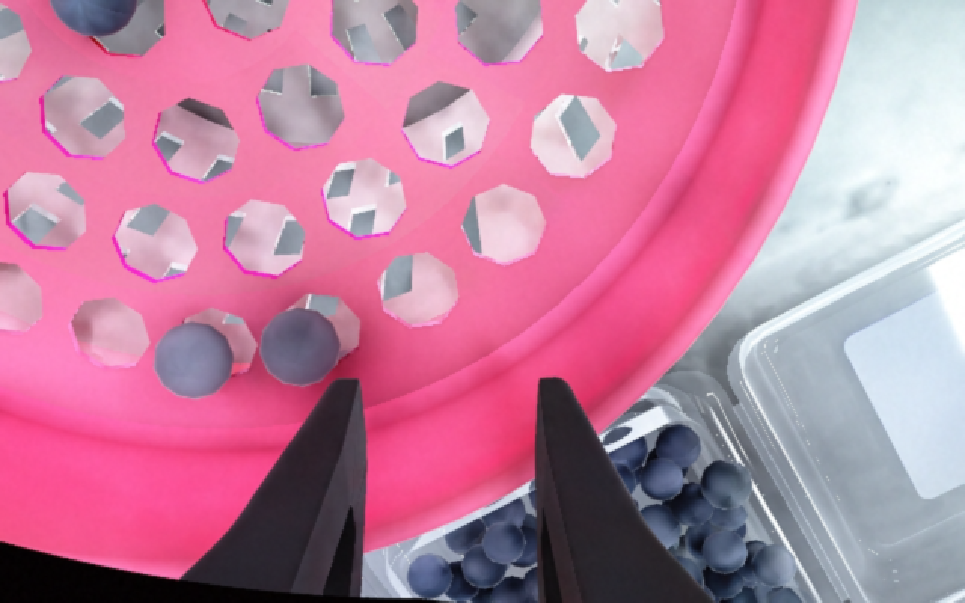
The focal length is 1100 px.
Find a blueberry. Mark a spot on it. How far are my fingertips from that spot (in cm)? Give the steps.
Where the fingertips would meet: at (450, 412), depth ~ 13.3 cm
Blueberry: at (192, 347), depth ~ 18.1 cm
Forward = object depth - fingertip depth = 18.1 - 13.3 = 4.8 cm
Right of the fingertips ~ -4.4 cm
Down from the fingertips ~ -0.6 cm
Distance = sqrt(forward**2 + right**2 + down**2) = sqrt(4.8**2 + (-4.4)**2 + (-0.6)**2) = 6.5 cm
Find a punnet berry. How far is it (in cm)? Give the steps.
Location: (667, 477)
Opposite edges: (646, 464), (676, 495)
Span in the image = sqrt((676 - 646)**2 + (495 - 464)**2) = 43 px
Real span ~ 1.2 cm
Distance = focal length * real span / span in the image = 1100 * 1.2 / 43 = 30.7 cm
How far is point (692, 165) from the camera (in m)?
0.178
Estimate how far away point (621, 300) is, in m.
0.176
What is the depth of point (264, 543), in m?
0.096
